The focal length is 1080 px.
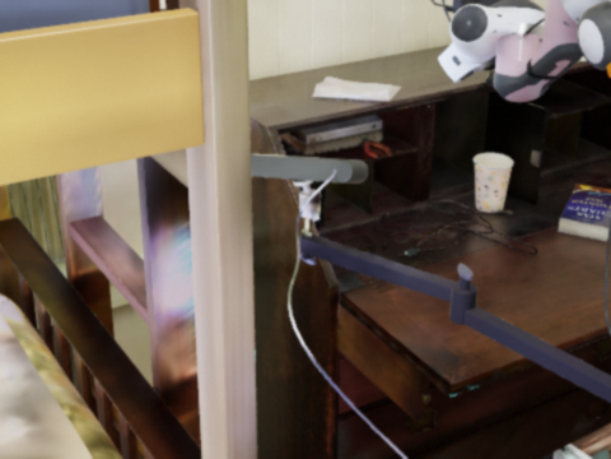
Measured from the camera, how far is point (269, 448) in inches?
94.24

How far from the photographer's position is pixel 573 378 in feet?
3.983

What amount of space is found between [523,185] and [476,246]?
255 mm

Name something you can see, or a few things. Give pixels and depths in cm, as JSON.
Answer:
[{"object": "speckled paper cup", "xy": [485, 185], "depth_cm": 230.6}, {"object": "black usb cable", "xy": [410, 251], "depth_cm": 214.1}, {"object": "folded paper", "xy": [337, 86], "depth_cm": 228.6}]

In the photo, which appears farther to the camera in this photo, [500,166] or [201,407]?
[500,166]

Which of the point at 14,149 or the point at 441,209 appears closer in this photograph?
the point at 14,149

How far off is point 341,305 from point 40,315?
544 mm

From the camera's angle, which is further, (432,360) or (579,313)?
(579,313)

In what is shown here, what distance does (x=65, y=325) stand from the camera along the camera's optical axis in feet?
5.524

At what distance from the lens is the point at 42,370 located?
68.08 inches

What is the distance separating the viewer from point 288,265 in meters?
2.120

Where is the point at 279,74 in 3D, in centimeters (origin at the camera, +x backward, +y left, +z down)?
(-239.6, 5.8, -34.2)

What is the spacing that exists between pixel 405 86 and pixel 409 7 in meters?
0.300

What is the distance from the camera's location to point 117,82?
0.973 m

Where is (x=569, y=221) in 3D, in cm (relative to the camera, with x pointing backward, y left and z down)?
(-223.8, -54.9, -1.7)

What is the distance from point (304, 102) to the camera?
86.72 inches

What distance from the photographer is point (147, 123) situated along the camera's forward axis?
100.3cm

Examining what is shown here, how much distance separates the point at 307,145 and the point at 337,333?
456 mm
